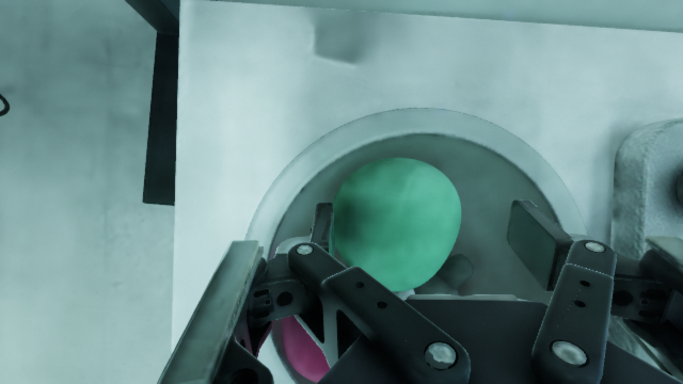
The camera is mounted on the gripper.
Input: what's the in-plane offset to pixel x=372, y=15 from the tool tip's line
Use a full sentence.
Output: To aim the arm at pixel x=372, y=15, jog it 2.3 cm left and 8.5 cm up.
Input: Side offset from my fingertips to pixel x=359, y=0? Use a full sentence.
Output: Lining my fingers up with pixel x=359, y=0 takes a sideways move of 2.9 cm left.
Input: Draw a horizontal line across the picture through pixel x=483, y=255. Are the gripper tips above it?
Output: Yes.
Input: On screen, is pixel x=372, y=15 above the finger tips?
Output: Yes.
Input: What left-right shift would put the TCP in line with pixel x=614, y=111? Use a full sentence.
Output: The lateral shift required before the jaws line up with pixel x=614, y=111 is 9.1 cm right.
